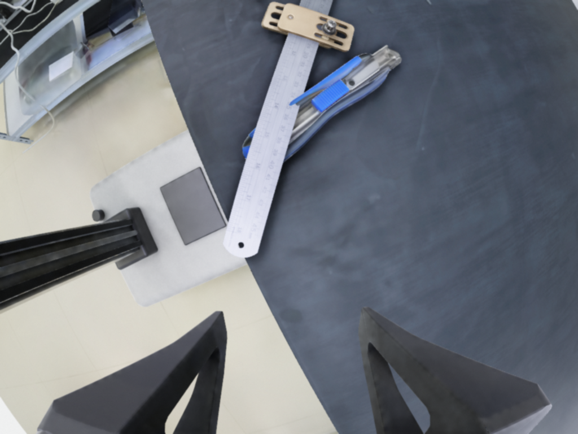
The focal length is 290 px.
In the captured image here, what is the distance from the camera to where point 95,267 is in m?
0.523

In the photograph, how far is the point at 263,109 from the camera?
211mm

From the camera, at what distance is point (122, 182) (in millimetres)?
822

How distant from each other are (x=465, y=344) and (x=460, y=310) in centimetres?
4.9

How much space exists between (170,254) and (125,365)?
755 millimetres

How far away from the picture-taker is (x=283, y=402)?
3.672 feet

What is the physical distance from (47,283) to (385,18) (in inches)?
24.56

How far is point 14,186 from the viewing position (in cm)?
98.6

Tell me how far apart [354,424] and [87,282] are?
1.260 metres

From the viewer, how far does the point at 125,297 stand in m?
1.053

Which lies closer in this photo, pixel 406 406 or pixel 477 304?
pixel 406 406

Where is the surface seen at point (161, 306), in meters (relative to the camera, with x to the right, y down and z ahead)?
(-0.527, 0.368, 1.062)

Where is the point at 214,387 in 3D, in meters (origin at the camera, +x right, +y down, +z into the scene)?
(-0.026, 0.059, 0.085)

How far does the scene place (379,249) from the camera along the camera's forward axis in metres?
0.243

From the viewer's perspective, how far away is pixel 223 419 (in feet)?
3.666

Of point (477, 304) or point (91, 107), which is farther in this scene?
point (91, 107)

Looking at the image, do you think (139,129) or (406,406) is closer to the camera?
(406,406)
